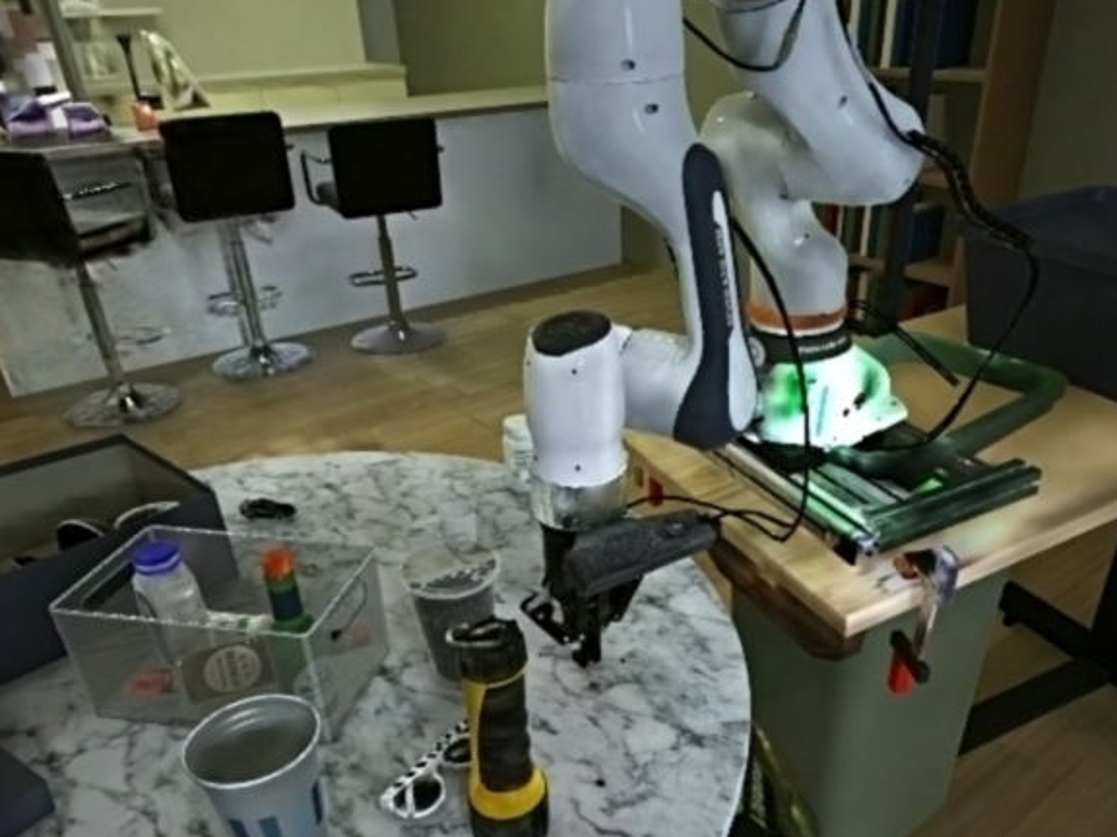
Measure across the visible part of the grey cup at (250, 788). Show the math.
True size ≈ 8.3 cm
Edge pixels: (205, 792), (321, 783)
Size in the image = √((321 − 205)² + (792 − 783)²) = 116 px
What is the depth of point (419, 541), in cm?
113.9
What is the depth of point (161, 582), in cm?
84.7
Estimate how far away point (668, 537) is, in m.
0.79
